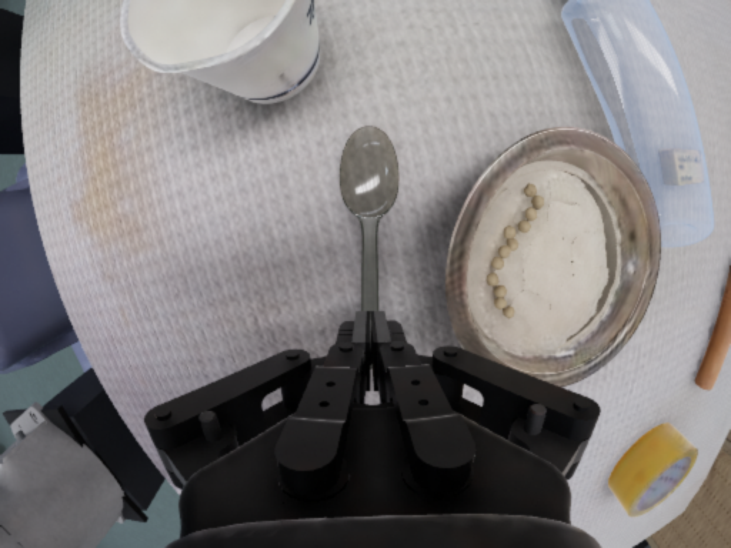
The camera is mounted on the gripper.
How far away from the viewer does the smoky clear spoon at (370, 193) sit? -> 164 mm.
Which has the larger distance to the camera, the surface at (29, 141) or the translucent blue bottle at (633, 72)? -> The surface at (29, 141).
Please report the distance between the lens and the surface at (250, 393). -> 87 mm.
What depth does the camera see the steel bowl at (603, 174) at? -> 138 mm.
Depth reading at the surface at (103, 241)? -> 171 mm.
Tell me the distance from the camera to the surface at (383, 407). -> 83 mm.
depth from camera for the surface at (650, 216) -> 129 mm.
